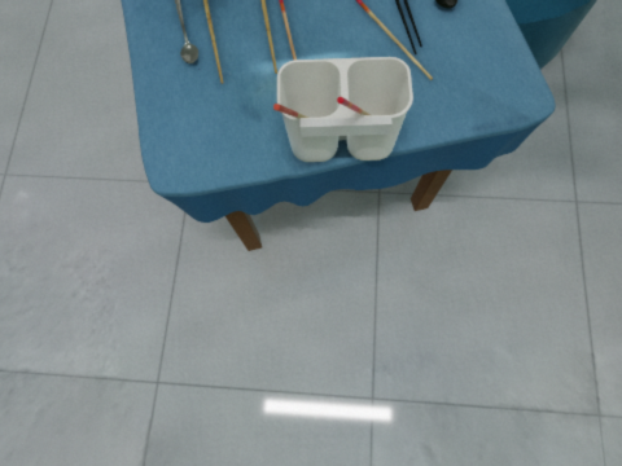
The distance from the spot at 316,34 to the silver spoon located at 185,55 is 19.7 cm.
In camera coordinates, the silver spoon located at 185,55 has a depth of 66.0 cm.
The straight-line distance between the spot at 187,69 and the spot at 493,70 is 44.5 cm.
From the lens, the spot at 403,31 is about 66.3 cm away.
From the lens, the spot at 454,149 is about 64.6 cm away.
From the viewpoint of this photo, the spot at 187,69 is 65.6 cm away.
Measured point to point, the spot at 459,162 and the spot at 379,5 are 27.1 cm apart.
